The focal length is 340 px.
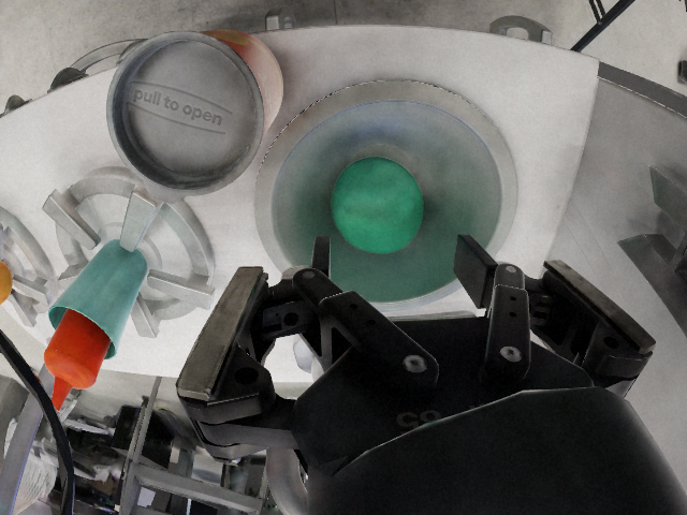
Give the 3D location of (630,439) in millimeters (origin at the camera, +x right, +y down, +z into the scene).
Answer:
(41, 26, 30)

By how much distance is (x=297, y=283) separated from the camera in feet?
0.382

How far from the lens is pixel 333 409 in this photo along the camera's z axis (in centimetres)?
7.0

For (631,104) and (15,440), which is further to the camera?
(15,440)

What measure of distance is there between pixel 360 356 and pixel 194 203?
15.4 centimetres

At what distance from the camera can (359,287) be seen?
0.252 m

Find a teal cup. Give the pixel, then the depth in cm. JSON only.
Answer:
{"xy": [114, 275], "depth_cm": 16.8}

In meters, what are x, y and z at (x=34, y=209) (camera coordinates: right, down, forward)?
(-0.242, -0.037, 0.183)

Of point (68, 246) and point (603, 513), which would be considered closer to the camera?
point (603, 513)

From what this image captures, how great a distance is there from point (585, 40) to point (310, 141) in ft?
1.758

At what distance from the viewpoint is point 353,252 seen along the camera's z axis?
26.4 cm

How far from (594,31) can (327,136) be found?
1.679 ft

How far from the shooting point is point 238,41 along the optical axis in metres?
0.109

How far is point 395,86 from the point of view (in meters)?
0.149

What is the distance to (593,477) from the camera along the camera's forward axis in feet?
0.086

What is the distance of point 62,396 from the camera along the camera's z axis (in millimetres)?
124

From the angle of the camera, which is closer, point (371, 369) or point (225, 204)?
point (371, 369)

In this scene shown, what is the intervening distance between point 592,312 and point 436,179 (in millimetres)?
169
